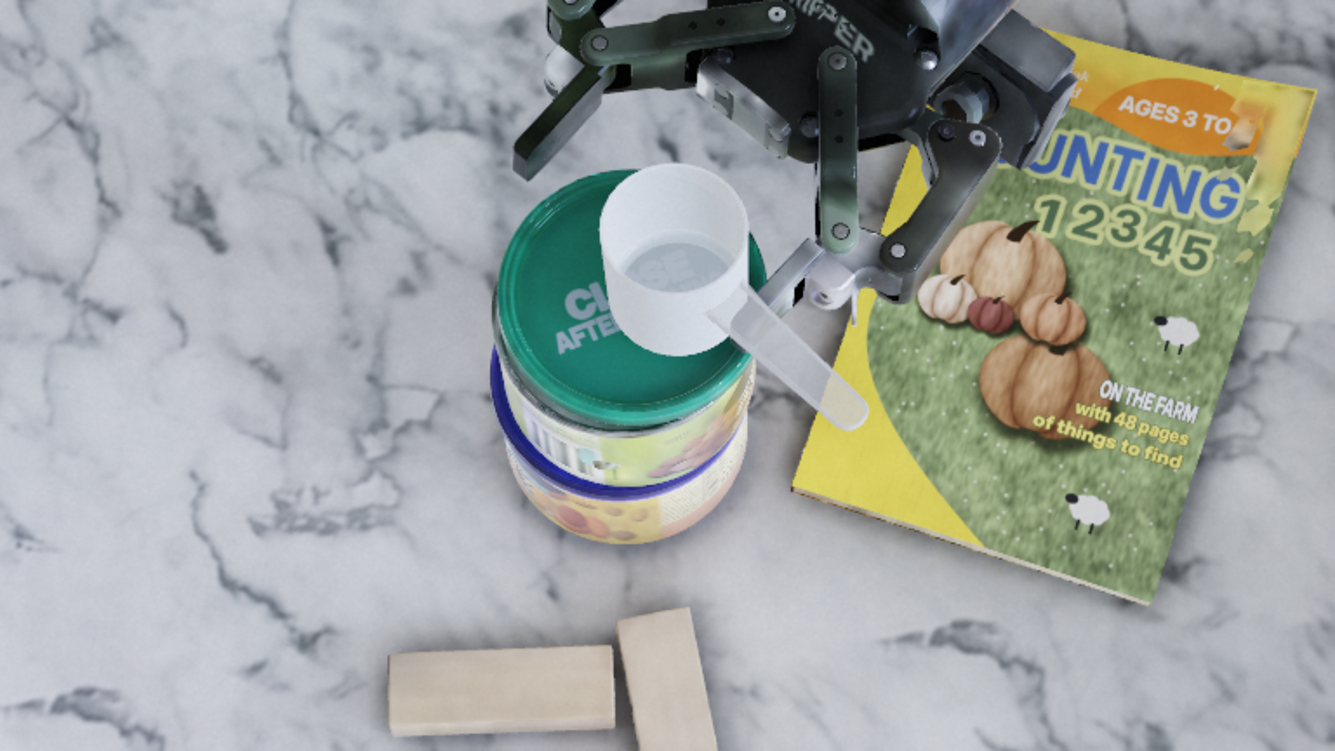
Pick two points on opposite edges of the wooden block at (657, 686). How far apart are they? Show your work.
Physical span ~ 2.6 cm
Opposite edges: (627, 693), (703, 677)
Apparent span = sqrt((703 - 627)**2 + (693 - 677)**2) = 78 px
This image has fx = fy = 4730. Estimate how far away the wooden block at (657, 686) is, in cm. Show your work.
Distance from the camera = focal length * physical span / apparent span = 4730 * 2.6 / 78 = 157.7 cm
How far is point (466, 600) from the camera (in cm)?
161.6
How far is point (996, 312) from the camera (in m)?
1.64
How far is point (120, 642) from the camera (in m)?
1.61
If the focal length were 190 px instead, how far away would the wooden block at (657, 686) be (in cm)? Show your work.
Distance from the camera = focal length * physical span / apparent span = 190 * 2.6 / 78 = 6.3 cm
